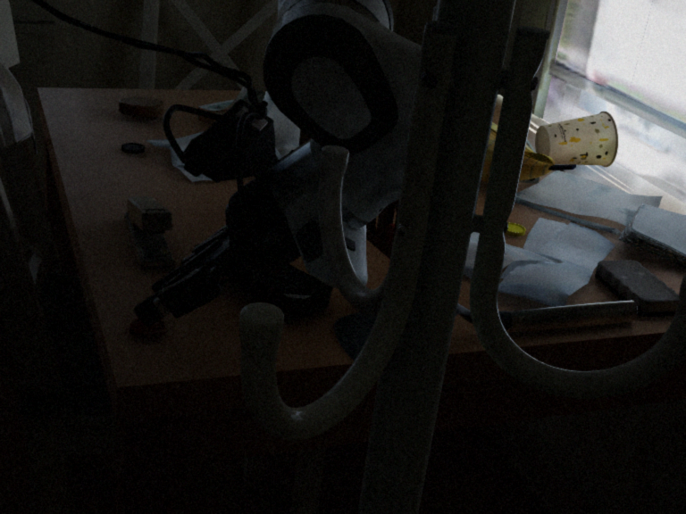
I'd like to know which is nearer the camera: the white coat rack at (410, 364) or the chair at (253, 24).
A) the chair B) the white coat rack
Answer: B) the white coat rack
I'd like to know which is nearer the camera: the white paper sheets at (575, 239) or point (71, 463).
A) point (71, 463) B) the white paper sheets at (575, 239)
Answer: B) the white paper sheets at (575, 239)
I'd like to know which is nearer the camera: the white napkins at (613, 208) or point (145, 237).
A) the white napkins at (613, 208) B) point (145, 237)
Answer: B) point (145, 237)
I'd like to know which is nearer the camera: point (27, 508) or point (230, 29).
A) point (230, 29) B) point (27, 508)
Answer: B) point (27, 508)
